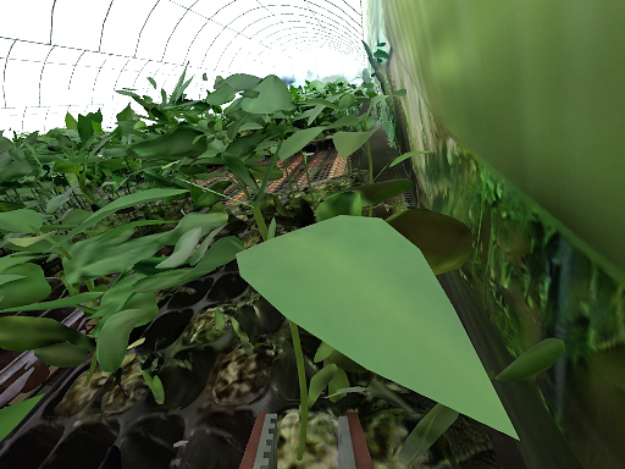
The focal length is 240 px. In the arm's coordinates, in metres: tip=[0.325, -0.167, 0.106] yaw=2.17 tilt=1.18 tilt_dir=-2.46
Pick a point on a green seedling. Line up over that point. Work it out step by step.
Green seedling: at (223, 95)
Where the gripper would land: (319, 463)
Gap right in the picture ≈ -0.060 m
Gap up in the picture ≈ 0.233 m
Picture right, in the arm's axes = (cos(yaw), sin(yaw)) = (cos(2.17), sin(2.17)) = (-0.564, 0.826)
Picture up, in the arm's axes = (-sin(yaw), cos(yaw)) = (-0.826, -0.564)
Move = gap right * picture right + gap up * picture up = -0.060 * (-0.564, 0.826) + 0.233 * (-0.826, -0.564) = (-0.159, -0.181) m
Target = tip + move = (0.325, -0.167) + (-0.159, -0.181) = (0.166, -0.348) m
Distance to move = sqrt((-0.159)^2 + (-0.181)^2) = 0.241 m
Already lined up (within 0.02 m)? 0.241 >= 0.02, so no
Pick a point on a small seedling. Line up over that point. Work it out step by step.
Small seedling: at (59, 200)
Where the gripper would land: (319, 463)
Gap right in the picture ≈ -0.193 m
Gap up in the picture ≈ 0.144 m
Picture right, in the arm's axes = (cos(yaw), sin(yaw)) = (cos(2.17), sin(2.17)) = (-0.564, 0.826)
Picture up, in the arm's axes = (-sin(yaw), cos(yaw)) = (-0.826, -0.564)
Move = gap right * picture right + gap up * picture up = -0.193 * (-0.564, 0.826) + 0.144 * (-0.826, -0.564) = (-0.010, -0.241) m
Target = tip + move = (0.325, -0.167) + (-0.010, -0.241) = (0.315, -0.408) m
Distance to move = sqrt((-0.010)^2 + (-0.241)^2) = 0.241 m
Already lined up (within 0.02 m)? 0.241 >= 0.02, so no
